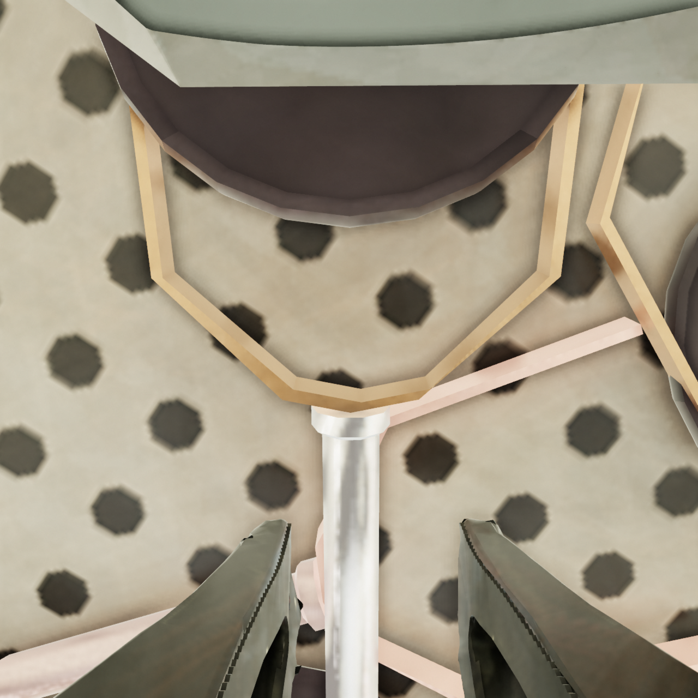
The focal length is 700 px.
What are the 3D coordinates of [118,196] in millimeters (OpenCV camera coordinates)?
(-37, -24, 113)

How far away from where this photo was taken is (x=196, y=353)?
0.12 m

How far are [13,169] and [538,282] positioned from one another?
83 mm

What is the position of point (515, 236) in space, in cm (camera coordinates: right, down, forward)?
(2.7, -1.8, 11.4)

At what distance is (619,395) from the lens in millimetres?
120

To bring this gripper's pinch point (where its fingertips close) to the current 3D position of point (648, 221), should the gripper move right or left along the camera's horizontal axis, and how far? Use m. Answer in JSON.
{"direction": "right", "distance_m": 0.044}

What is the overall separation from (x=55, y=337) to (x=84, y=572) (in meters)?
0.04

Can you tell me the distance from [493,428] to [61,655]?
0.09 m

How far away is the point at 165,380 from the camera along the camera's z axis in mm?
120

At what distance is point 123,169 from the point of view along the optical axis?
0.366ft

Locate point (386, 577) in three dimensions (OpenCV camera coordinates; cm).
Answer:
(0.7, 4.2, 12.8)

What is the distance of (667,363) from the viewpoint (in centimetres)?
10.9

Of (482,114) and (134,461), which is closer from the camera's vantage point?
(482,114)

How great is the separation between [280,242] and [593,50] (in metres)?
0.10

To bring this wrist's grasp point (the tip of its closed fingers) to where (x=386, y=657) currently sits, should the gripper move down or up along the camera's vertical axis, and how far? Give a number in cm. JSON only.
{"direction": "down", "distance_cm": 2.3}

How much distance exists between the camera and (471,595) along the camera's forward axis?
0.298ft

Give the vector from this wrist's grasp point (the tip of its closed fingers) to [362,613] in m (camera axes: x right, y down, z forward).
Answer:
(-0.002, 0.011, 0.006)

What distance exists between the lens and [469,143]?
0.09 meters

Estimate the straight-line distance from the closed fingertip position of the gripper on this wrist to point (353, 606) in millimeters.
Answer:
11

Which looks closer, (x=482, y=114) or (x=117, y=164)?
(x=482, y=114)

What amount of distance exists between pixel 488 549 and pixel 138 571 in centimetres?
7.0

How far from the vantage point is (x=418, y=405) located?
0.11m

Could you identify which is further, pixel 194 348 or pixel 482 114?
pixel 194 348

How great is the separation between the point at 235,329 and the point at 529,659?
6.1 cm

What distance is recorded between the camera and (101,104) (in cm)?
10.9
